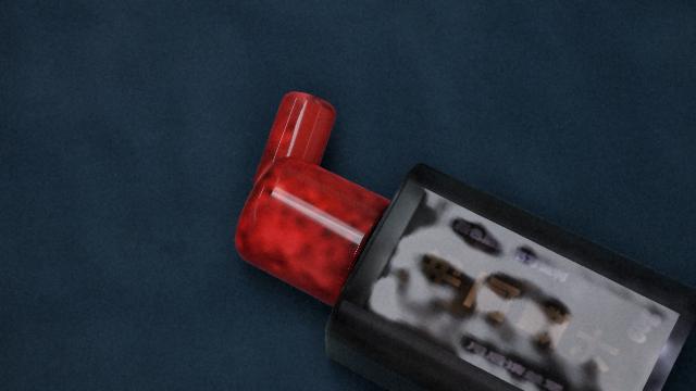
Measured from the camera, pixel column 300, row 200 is 46.9 cm away.
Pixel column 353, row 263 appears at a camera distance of 46.6 cm.
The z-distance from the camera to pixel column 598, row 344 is 45.6 cm.
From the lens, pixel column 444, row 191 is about 46.8 cm away.
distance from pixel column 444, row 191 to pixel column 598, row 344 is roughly 4.6 cm
